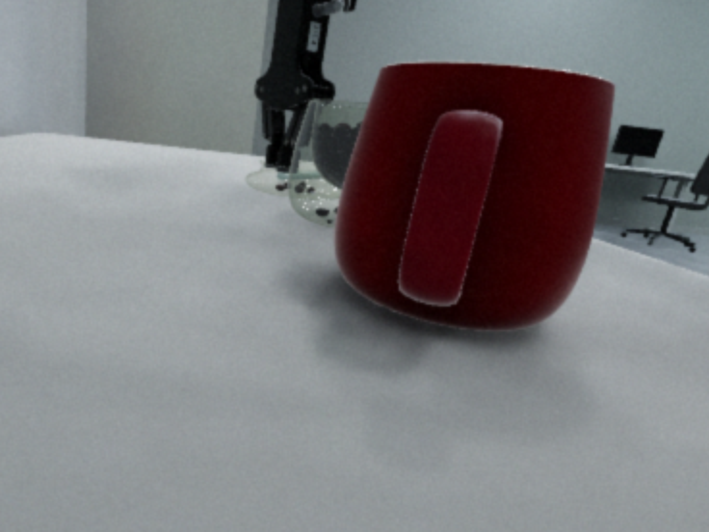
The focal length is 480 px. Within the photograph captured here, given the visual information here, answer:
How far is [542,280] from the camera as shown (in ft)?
0.557

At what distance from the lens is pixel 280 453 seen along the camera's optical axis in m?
0.095

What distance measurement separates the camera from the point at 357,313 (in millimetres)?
178

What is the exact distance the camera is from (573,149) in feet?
0.533

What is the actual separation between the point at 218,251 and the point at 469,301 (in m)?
0.116

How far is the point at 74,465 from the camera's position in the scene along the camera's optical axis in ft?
0.253

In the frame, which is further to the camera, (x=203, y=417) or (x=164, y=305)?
(x=164, y=305)

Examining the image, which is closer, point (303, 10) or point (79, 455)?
point (79, 455)

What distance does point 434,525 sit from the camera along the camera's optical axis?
0.287ft

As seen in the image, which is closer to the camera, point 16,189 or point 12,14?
point 16,189

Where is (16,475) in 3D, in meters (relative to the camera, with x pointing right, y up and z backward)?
(-0.058, -0.036, -0.072)

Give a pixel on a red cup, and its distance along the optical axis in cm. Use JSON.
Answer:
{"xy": [463, 147], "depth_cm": 12.8}

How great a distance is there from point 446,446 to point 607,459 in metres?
0.037

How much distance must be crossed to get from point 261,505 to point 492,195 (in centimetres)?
11.4

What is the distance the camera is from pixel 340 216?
192 millimetres

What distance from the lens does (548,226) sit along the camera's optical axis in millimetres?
164

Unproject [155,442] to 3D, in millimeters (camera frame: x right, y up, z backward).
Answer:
(-39, -35, -88)

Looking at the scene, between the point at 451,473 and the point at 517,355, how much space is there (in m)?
0.075

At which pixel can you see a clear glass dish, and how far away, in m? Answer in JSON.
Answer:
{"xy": [278, 186], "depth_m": 0.391}
